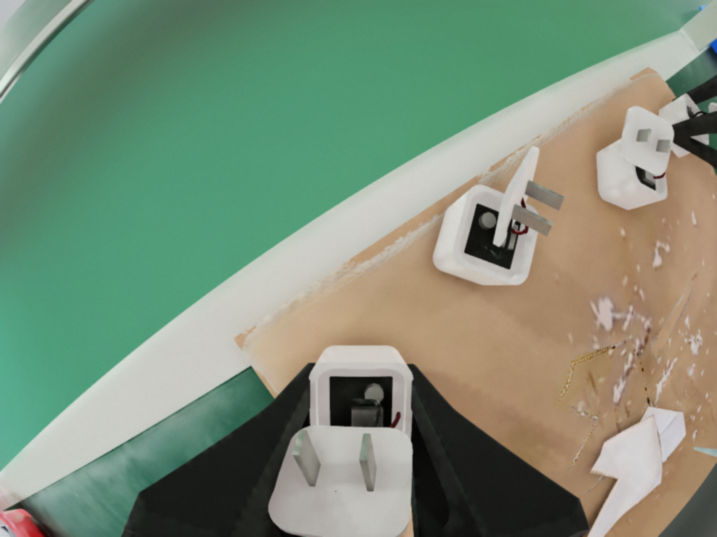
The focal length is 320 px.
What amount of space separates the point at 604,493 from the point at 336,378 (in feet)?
0.699

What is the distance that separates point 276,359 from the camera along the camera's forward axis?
13.4 cm

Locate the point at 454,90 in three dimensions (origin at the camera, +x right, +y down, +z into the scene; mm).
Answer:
(54, -102, 155)

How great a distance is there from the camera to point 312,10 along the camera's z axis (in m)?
0.160

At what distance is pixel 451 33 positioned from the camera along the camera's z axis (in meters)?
0.158

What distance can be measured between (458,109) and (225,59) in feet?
0.480

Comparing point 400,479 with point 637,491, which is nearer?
point 400,479

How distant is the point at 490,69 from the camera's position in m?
0.156

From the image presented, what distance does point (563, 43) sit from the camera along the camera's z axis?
0.158 metres

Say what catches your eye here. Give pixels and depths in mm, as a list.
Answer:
- white paper tissue (645, 458): 124 mm
- white plug housing (348, 482): 54 mm

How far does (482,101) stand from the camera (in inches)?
6.07

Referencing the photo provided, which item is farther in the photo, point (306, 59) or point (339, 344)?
point (306, 59)

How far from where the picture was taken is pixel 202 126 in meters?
0.154

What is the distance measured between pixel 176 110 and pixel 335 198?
0.392 ft

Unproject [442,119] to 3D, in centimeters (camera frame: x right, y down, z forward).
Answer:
(4.6, -8.1, 15.3)

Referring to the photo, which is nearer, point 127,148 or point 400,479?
point 400,479

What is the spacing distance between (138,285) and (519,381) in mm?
208

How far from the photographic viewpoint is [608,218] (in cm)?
13.7
